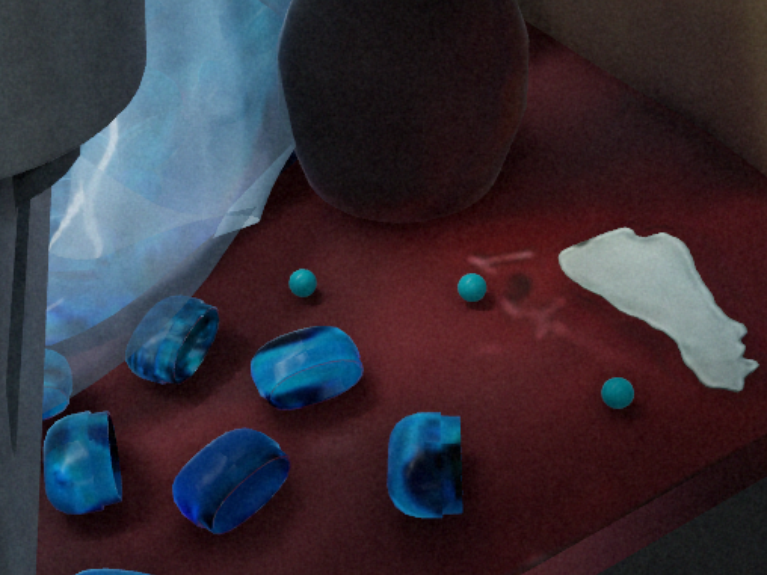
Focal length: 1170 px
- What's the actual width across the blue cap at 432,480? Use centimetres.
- approximately 2.2 centimeters
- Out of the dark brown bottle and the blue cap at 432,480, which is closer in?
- the blue cap
